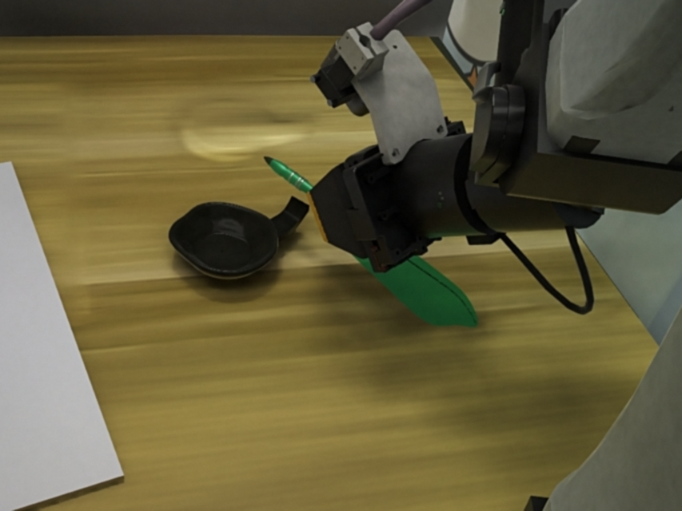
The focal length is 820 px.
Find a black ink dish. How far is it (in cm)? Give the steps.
Position in the image: (207, 226)
Edges: (171, 244), (290, 235)
Span in pixels = √((290 - 171)² + (244 - 235)²) = 119 px
True span ≈ 8.4 cm
Distance from the camera = focal length × true span / span in pixels = 820 × 8.4 / 119 = 57.9 cm
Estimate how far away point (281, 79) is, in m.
0.78
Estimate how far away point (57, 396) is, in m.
0.46
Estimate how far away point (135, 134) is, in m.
0.68
